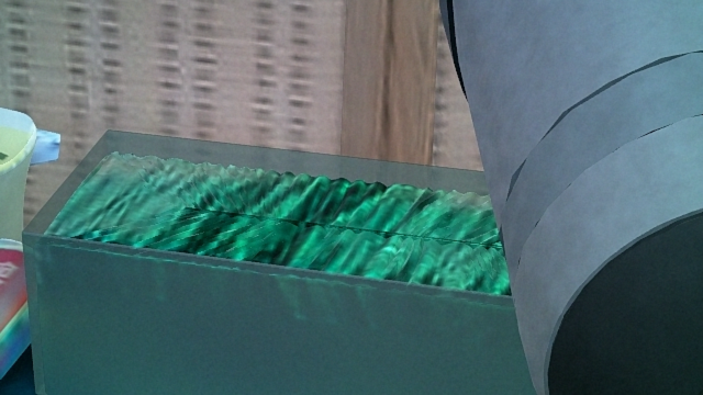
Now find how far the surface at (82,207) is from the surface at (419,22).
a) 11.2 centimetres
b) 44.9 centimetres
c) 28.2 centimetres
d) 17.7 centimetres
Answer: b
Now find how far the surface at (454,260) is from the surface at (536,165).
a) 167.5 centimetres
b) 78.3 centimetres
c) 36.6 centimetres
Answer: c
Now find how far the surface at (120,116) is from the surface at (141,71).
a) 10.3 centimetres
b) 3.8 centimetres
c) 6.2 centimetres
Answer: b
